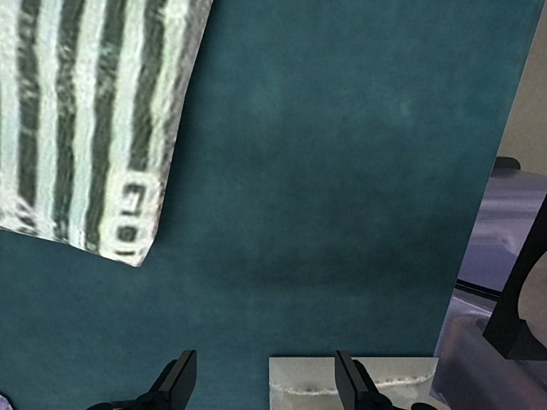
The scene depth at point <70, 203> is 15 cm.
A string stretched from point <309, 267> to point <430, 372> would measure 18 cm.
From the lens, point <309, 267> is about 23 cm away.
Comparing how far point <359, 148> and point <315, 339> are from the camera, the farther is point <315, 339>.
Point <502, 88> is at a depth of 18 cm.
In the depth comparison of point <507, 253> and point <430, 372>, the closer one is point <430, 372>.
Straight-line distance, point <359, 148> to point <70, 203>: 20 cm.
